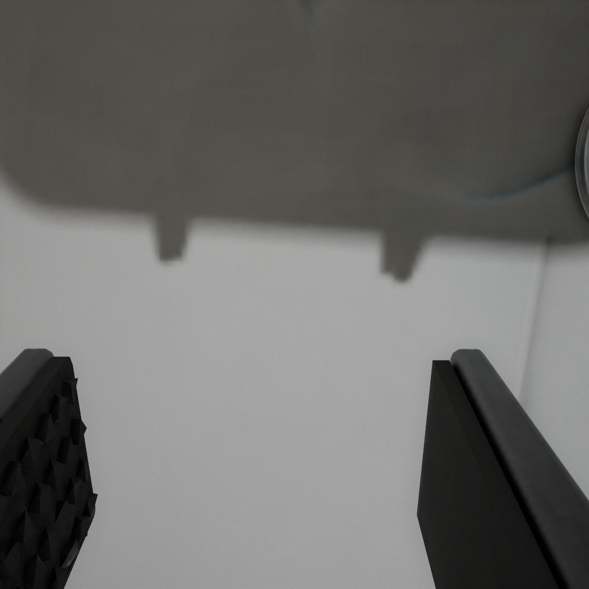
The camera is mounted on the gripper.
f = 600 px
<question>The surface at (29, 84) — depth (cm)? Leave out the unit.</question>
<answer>14.6</answer>
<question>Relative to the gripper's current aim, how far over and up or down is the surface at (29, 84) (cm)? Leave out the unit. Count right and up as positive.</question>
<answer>(-5.9, +3.7)</answer>
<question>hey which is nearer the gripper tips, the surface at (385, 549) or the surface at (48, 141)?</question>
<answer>surface at (385, 549)</answer>
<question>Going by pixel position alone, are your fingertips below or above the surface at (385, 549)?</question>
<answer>above</answer>
